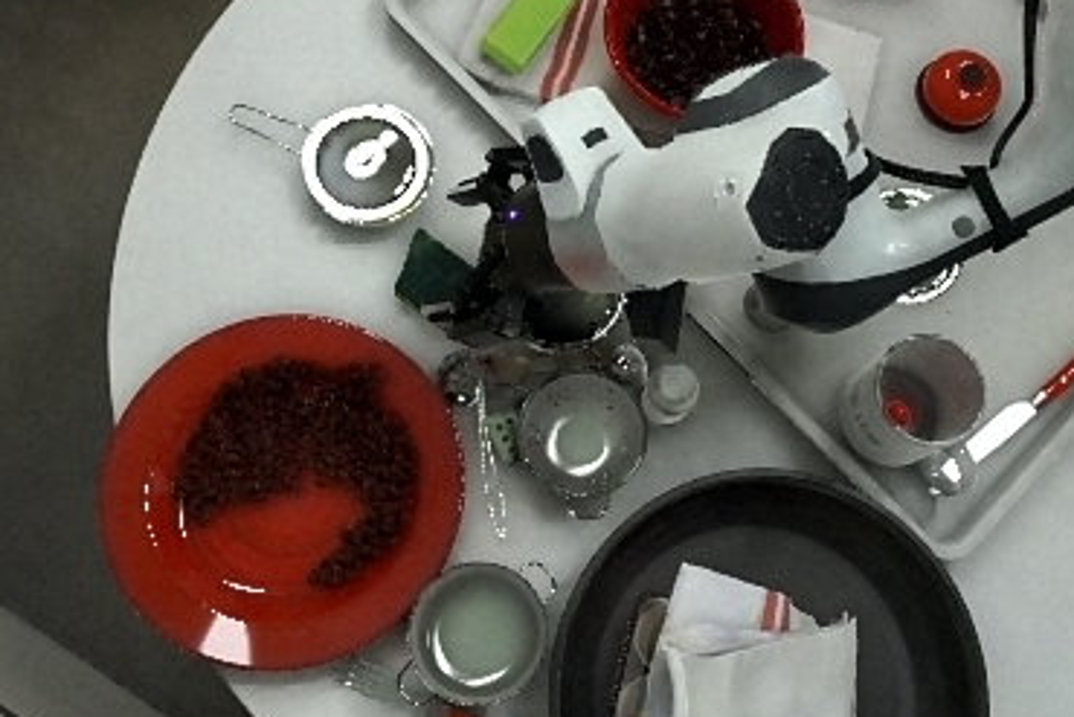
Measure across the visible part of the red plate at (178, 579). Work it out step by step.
Actual size ~ 25.8 cm
Edges: (150, 624), (414, 360)
Apparent size = sqrt((414 - 150)**2 + (624 - 360)**2) = 373 px
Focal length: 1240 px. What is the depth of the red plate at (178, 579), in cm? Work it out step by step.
Distance = focal length * actual size / apparent size = 1240 * 25.8 / 373 = 85.8 cm
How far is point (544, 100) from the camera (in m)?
1.02
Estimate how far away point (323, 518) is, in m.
0.92
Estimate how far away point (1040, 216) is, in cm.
76.2
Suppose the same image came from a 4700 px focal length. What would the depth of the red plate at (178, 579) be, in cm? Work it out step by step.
Distance = focal length * actual size / apparent size = 4700 * 25.8 / 373 = 325.1 cm
